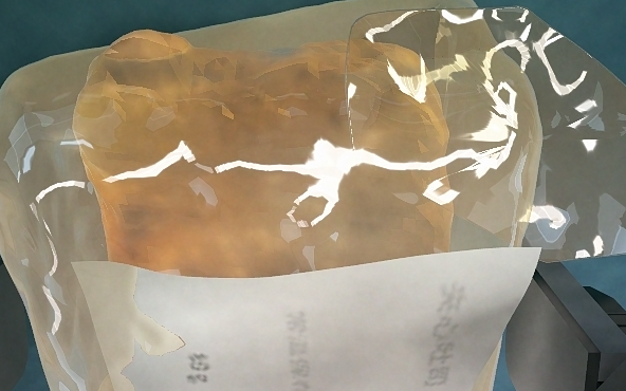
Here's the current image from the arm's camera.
Depth estimate for the spot at pixel <207, 352>, please. I need it in metres. 0.116
How far away does the spot at pixel <53, 22> sit from the point where this was shot, in metres? 0.137
How far away from the viewer does the spot at pixel <145, 299> sit, in metres? 0.109
The spot at pixel <187, 388> vs the spot at pixel <571, 335>, which is nearer the lens? spot at pixel <571, 335>
